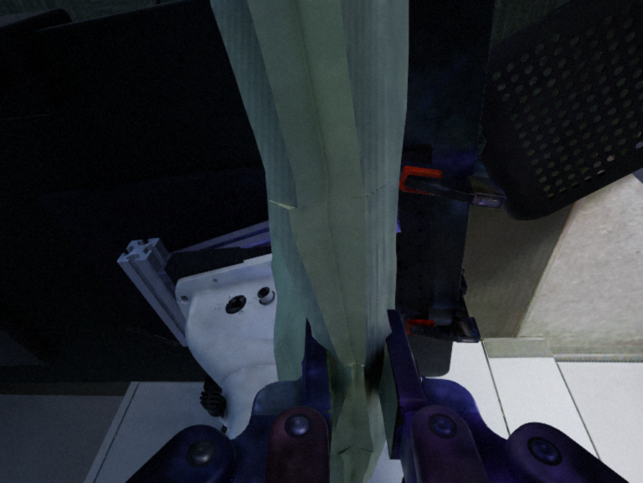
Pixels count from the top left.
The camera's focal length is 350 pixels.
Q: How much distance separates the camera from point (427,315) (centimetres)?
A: 50.5 cm
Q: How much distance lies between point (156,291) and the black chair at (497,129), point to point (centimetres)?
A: 62.6 cm
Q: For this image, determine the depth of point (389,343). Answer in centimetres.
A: 9.9 cm
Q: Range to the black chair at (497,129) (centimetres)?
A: 64.2 cm
